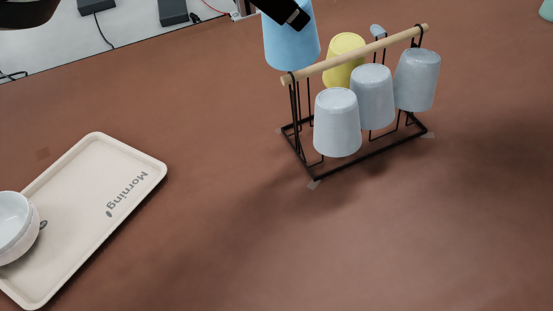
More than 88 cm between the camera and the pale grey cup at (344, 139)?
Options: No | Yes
No
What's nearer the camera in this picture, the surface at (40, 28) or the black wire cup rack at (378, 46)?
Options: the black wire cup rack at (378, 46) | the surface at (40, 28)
the black wire cup rack at (378, 46)
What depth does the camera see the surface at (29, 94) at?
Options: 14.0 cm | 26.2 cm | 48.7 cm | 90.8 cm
90.8 cm
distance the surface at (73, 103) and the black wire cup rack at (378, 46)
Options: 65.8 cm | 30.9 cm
65.8 cm
